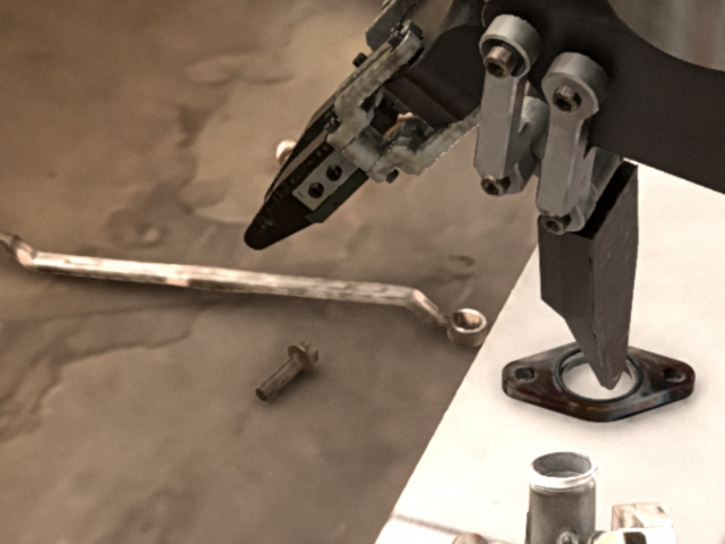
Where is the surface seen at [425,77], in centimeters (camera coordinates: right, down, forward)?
(2.0, -6.1, 92.5)

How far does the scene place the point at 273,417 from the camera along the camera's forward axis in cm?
100.1

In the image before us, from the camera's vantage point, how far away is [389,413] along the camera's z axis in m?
1.004

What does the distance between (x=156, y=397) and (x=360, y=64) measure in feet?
0.441

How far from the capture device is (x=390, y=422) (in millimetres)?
1000

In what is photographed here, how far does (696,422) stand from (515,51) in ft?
1.458

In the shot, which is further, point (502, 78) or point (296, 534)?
point (296, 534)

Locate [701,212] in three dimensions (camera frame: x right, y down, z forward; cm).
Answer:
(12.0, -2.1, 103.0)

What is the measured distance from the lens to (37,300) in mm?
1050

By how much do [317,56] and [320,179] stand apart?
7.77 inches

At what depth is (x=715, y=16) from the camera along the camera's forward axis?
1.515 feet

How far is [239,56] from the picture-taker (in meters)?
1.171

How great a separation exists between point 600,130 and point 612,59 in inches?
0.81

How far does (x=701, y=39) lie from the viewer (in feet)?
1.533

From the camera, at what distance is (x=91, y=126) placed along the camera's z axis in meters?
1.133

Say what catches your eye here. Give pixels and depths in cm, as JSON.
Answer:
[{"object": "small metal bolt", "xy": [308, 355], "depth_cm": 101.1}, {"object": "dark diamond-shaped flange", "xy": [651, 397], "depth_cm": 94.4}]
